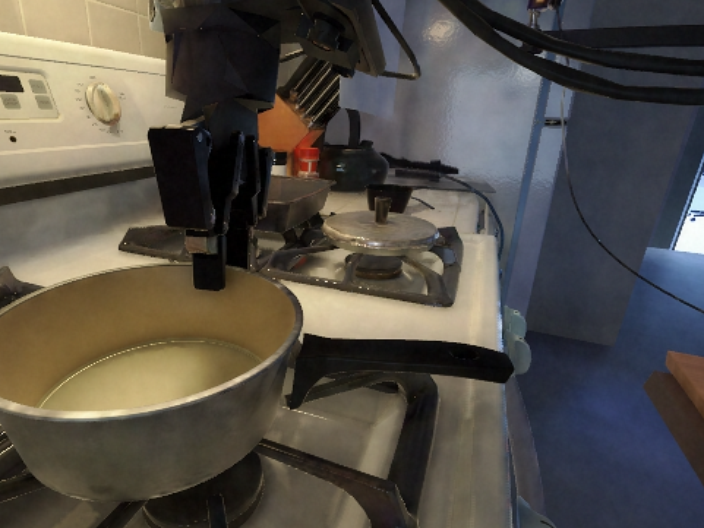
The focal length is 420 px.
> i need the depth for the silver pot lid @ (357, 227)
In millimetres, please.
547mm
> Work out how far the spot at (264, 144) is from the camera's viewpoint. In millimetres, please.
879mm
> What's the depth to the spot at (534, 389)? In millimetres, please.
1918mm
> farther from camera: the burner grate @ (441, 293) or the spot at (335, 190)?
The spot at (335, 190)
> Looking at this photo, is the spot at (217, 19) farther from the camera than the spot at (502, 404)? True or false?
False
> The spot at (335, 451): less than 390mm from camera? True or false?
True
> How far is the spot at (335, 451) located from the silver pot lid @ (357, 227)? In millimetres, please.
314mm
